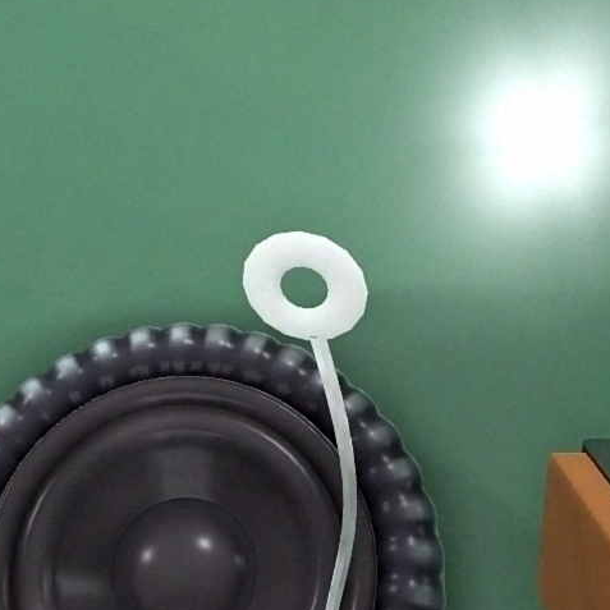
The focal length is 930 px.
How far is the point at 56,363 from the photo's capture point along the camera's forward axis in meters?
0.113

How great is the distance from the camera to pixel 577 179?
0.503 feet

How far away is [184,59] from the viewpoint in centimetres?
16.2

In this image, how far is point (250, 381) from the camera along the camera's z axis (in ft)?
0.368

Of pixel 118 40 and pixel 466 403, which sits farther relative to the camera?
pixel 118 40

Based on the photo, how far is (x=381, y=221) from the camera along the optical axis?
149 mm

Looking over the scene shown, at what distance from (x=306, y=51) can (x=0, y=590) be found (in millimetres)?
103

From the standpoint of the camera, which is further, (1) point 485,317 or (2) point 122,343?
(1) point 485,317

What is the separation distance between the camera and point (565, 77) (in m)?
0.162

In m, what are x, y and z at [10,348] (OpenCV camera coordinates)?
(-0.044, 0.007, 0.139)

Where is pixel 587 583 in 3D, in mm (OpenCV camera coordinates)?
(21, 21, 72)

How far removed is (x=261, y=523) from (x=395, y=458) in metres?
0.018

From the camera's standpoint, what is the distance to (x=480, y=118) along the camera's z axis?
0.158 meters

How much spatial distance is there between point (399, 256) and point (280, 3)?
5.4 cm

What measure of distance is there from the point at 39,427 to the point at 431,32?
100 mm

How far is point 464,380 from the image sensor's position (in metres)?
0.138

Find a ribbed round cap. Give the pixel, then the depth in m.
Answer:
(219,496), 0.113 m

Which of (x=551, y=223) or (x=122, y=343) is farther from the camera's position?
(x=551, y=223)
